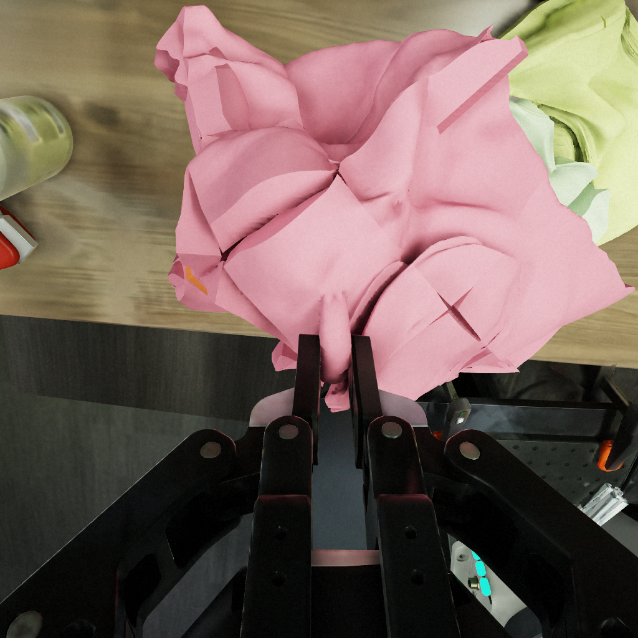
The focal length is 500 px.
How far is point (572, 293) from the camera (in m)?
0.207
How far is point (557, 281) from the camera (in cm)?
19.8
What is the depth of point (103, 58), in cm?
49.0
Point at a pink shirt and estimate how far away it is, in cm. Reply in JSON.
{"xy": [455, 224], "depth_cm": 17.2}
